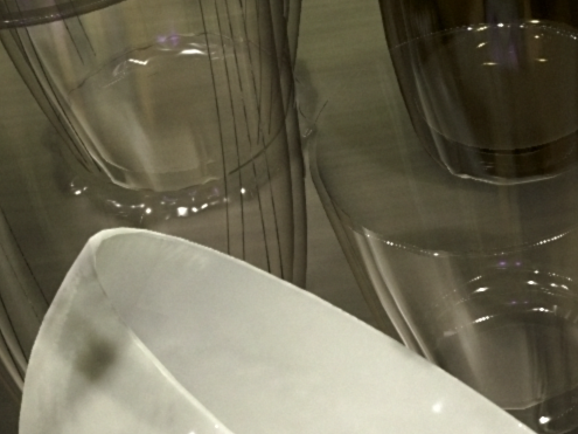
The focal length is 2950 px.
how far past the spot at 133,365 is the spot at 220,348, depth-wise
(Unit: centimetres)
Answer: ~11.4 cm
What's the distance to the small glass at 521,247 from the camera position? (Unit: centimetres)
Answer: ~60.8 cm
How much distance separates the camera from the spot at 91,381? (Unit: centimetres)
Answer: ~51.7 cm
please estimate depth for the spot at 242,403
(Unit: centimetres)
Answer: ~62.9 cm
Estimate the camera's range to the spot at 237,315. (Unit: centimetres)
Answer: ~62.4 cm
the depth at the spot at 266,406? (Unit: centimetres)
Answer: ~63.2 cm
